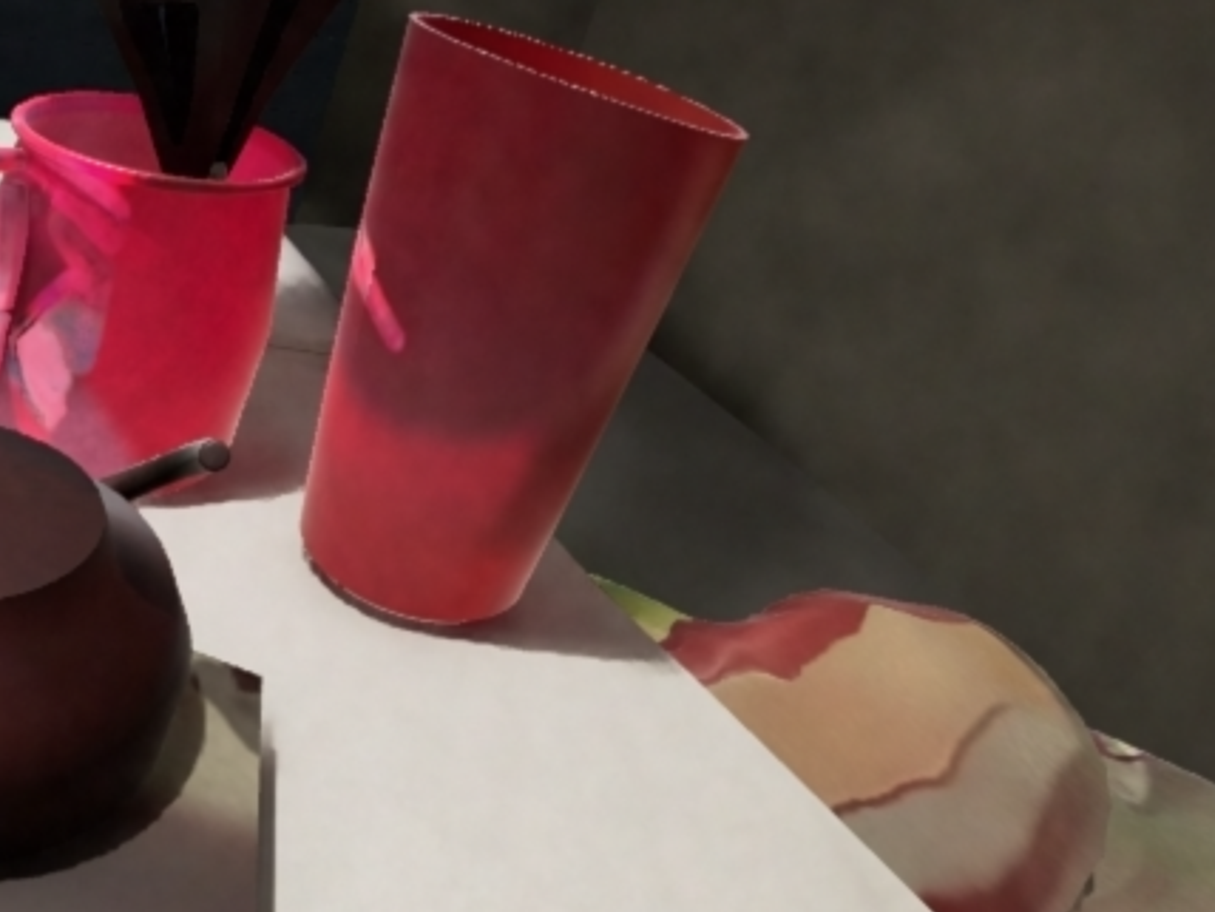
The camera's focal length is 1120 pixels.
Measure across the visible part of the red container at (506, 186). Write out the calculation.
Real span ≈ 8.1 cm
Opposite edges: (346, 287), (627, 381)
Span in pixels = √((627 − 346)² + (381 − 287)²) = 296 px
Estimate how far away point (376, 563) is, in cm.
32.2
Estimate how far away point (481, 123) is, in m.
0.248
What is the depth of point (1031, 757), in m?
0.513
